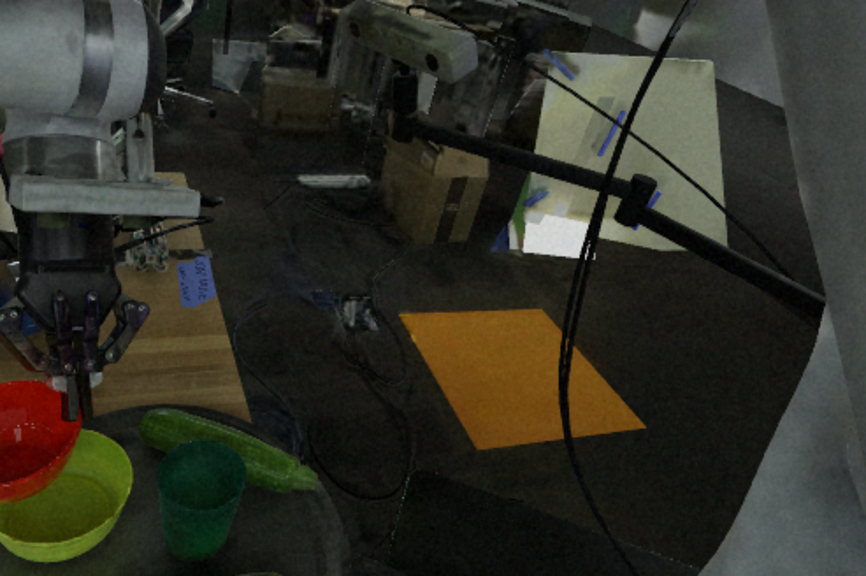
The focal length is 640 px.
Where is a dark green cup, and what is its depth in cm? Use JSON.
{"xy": [194, 478], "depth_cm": 59.0}
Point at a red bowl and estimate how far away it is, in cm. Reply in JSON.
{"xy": [14, 453], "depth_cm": 55.0}
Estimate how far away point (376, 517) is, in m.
1.545
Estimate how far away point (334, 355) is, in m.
2.014
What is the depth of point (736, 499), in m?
1.821
